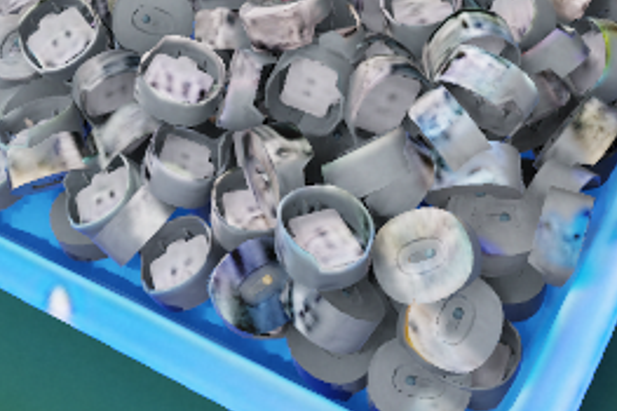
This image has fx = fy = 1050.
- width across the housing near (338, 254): 1.1 in
